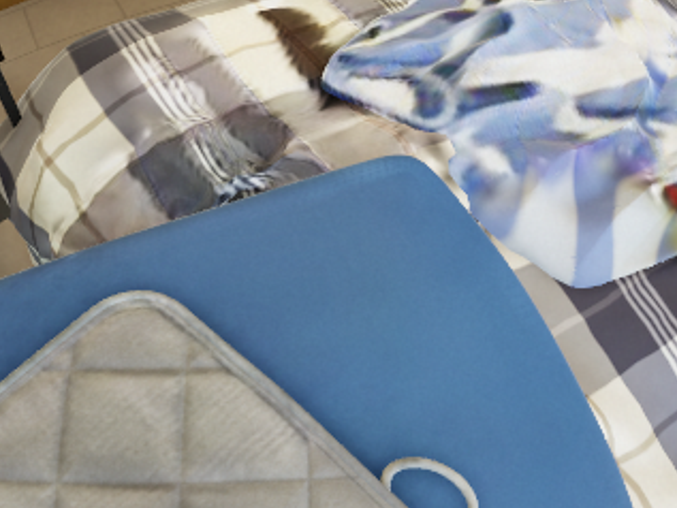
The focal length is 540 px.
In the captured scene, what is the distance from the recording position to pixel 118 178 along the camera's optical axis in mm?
482

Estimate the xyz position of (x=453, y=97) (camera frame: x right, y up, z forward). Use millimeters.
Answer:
(117, 154, 514)

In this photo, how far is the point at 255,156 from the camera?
50.1cm

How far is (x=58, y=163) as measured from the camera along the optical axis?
506 millimetres

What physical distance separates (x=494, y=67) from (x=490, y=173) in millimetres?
123

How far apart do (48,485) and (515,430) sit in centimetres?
22.3

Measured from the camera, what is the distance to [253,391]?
0.233 metres

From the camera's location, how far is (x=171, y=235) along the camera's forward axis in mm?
277

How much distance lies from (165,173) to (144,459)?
33.5cm

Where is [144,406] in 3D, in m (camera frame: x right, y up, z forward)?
(-0.083, -0.066, 0.217)

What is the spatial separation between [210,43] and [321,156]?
7.79 inches

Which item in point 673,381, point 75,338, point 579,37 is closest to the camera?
point 75,338

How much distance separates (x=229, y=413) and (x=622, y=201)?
466 mm

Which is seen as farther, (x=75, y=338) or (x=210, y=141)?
(x=210, y=141)

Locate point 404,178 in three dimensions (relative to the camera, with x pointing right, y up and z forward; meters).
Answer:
(0.040, 0.046, 0.323)

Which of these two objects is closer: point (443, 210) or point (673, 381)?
point (443, 210)

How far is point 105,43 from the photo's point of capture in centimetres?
57.6

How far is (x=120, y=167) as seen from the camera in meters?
0.488

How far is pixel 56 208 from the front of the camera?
1.687 ft

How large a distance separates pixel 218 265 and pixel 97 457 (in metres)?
0.115

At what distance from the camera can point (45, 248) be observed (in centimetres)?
57.3

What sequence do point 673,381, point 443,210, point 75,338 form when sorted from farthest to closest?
point 673,381, point 443,210, point 75,338

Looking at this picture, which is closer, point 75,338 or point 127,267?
point 75,338
